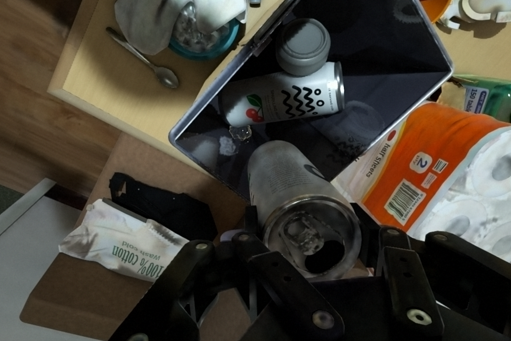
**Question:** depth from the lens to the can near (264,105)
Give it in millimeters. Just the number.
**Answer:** 324

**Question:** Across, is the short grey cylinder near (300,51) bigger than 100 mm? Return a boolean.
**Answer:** False

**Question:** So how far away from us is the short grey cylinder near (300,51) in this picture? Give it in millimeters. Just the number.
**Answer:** 282

